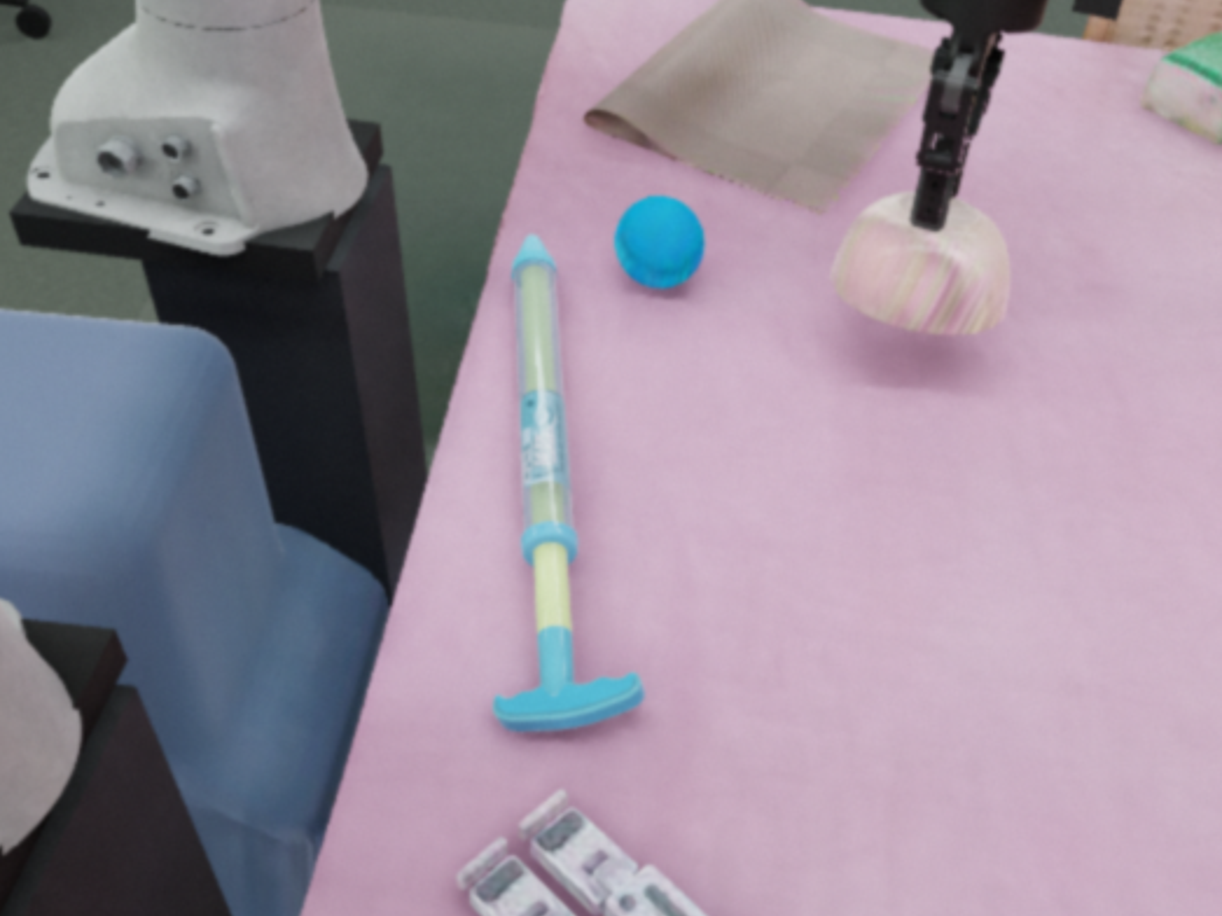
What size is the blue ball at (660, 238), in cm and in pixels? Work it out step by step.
Physical size ≈ 6.2 cm
Endpoints: (660, 196), (660, 287)
Apparent size = 287 - 196 = 91 px
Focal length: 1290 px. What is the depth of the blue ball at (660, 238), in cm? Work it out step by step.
Depth = focal length × physical size / apparent size = 1290 × 6.2 / 91 = 87.9 cm
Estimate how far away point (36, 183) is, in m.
0.885
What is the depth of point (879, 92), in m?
1.154
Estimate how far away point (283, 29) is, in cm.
81.6
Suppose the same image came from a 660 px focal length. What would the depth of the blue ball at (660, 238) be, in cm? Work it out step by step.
Depth = focal length × physical size / apparent size = 660 × 6.2 / 91 = 45.0 cm
